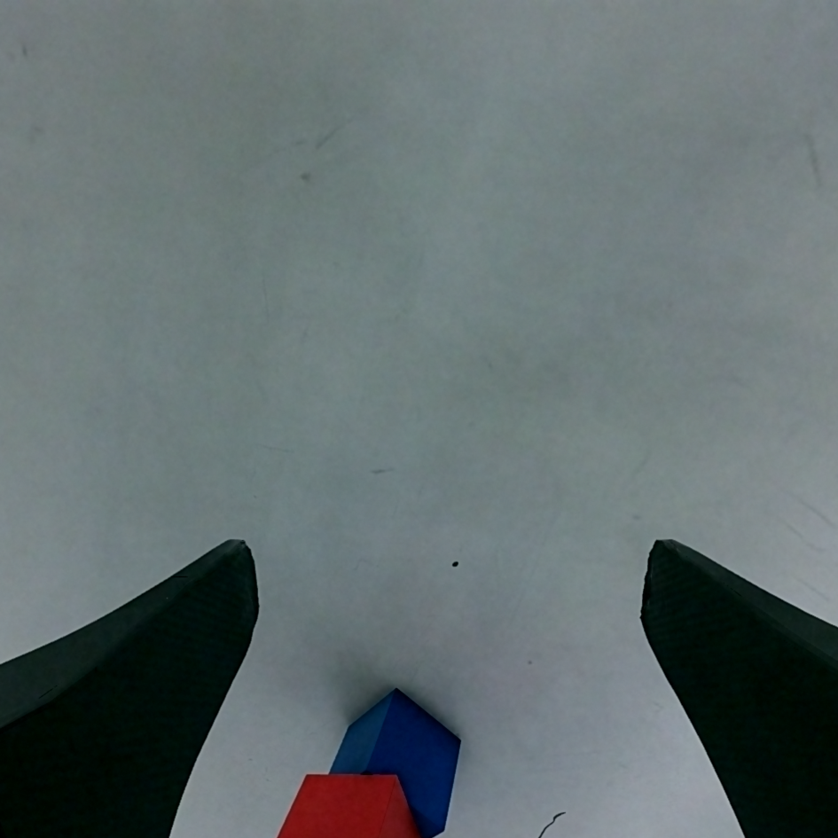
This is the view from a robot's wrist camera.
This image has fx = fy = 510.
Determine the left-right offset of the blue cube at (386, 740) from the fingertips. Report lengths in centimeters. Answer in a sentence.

The left/right gap between the gripper fingers and the blue cube at (386, 740) measures 3.1 centimetres left.

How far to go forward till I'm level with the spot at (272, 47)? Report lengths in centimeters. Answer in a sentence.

Measured along the approach axis, the fingertips are short of the spot at (272, 47) by 12.8 centimetres.

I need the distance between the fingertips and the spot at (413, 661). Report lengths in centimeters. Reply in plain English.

Straight-line range from the fingertips to the spot at (413, 661): 19.1 centimetres.

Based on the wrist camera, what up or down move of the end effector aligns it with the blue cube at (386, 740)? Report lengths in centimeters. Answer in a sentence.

Aligning the fingers with the blue cube at (386, 740), as seen in the wrist camera, takes a vertical move of 16.6 centimetres down.

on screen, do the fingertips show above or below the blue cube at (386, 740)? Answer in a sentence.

In the photo, the fingertips are above the blue cube at (386, 740).

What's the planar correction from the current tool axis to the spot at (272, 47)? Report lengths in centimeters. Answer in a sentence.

The planar move that aligns the end effector with the spot at (272, 47) is 6.6 centimetres left and 14.5 centimetres up.

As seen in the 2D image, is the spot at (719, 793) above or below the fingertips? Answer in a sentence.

In the 2D image, the spot at (719, 793) is below the fingertips.

